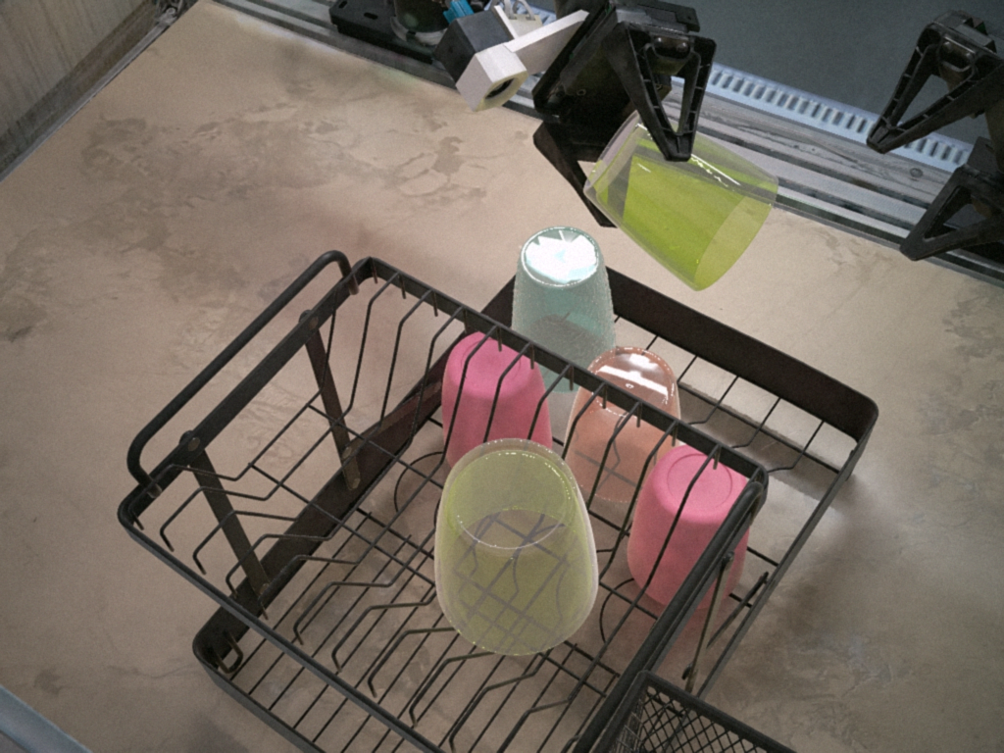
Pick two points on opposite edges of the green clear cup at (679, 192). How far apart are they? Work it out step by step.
Real size ≈ 7.5 cm
Edge pixels: (642, 249), (714, 140)
Apparent size = √((714 − 642)² + (249 − 140)²) = 131 px
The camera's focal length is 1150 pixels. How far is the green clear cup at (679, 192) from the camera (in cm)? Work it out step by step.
Depth = focal length × real size ÷ apparent size = 1150 × 7.5 ÷ 131 = 65.8 cm
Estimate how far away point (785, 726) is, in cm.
74.7
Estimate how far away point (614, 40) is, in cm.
64.8
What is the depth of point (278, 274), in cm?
98.0
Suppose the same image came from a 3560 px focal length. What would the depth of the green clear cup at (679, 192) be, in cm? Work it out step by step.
Depth = focal length × real size ÷ apparent size = 3560 × 7.5 ÷ 131 = 203.8 cm
